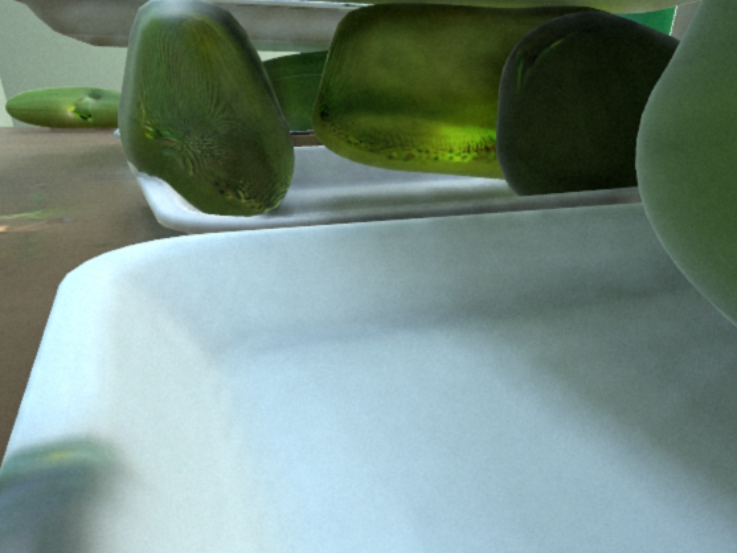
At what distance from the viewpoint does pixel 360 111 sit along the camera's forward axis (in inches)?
7.87

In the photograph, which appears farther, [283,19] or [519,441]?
[283,19]

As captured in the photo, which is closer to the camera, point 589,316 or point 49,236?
point 589,316

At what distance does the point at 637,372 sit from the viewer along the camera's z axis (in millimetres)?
87

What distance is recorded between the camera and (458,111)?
203 mm

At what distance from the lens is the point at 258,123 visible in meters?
0.172

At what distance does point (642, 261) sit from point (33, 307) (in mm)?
124

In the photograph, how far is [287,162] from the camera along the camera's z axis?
0.613ft

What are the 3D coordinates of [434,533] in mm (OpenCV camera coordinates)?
(6, 24, 56)

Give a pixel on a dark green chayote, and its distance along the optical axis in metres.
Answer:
(211, 152), 0.159 metres

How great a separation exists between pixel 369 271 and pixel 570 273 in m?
0.042

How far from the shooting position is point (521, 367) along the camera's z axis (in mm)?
88

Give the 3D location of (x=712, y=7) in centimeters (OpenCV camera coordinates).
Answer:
(3.6, -2.8, 6.1)

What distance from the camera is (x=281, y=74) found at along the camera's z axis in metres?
0.346

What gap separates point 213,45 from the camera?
0.161m

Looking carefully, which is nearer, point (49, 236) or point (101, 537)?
point (101, 537)

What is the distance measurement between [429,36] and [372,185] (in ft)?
0.214

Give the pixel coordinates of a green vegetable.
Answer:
[65,113]

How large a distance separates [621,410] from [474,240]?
0.047 meters
